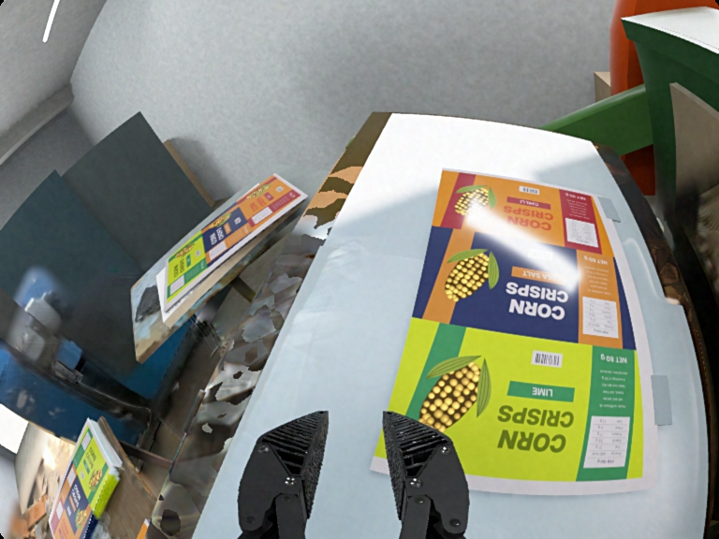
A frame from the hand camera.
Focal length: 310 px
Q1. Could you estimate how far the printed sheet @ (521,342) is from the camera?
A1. 29.2 centimeters

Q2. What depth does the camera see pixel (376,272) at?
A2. 38.2 centimeters

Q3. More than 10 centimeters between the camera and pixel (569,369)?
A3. Yes

